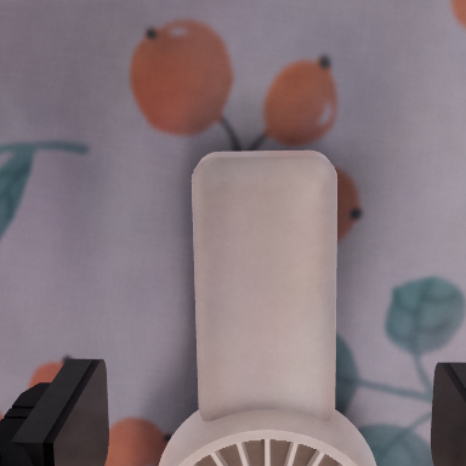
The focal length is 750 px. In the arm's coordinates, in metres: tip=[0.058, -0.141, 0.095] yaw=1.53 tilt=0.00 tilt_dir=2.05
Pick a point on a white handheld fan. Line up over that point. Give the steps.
White handheld fan: at (237, 245)
Going straight down, the gripper lands at: (267, 342)
Error right in the picture ≈ -0.007 m
Error up in the picture ≈ 0.025 m
Picture right, in the arm's axes = (cos(yaw), sin(yaw)) = (cos(1.53), sin(1.53)) = (0.041, 0.999)
Picture up, in the arm's axes = (-sin(yaw), cos(yaw)) = (-0.999, 0.041)
Move = error right × picture right + error up × picture up = -0.007 × (0.041, 0.999) + 0.025 × (-0.999, 0.041) = (-0.025, -0.006) m
Goal = tip + move = (0.058, -0.141) + (-0.025, -0.006) = (0.033, -0.147) m
Length of the move = √((-0.025)² + (-0.006)²) = 0.026 m
Lined up before the move (within 0.02 m)? 0.026 ≥ 0.02, so no
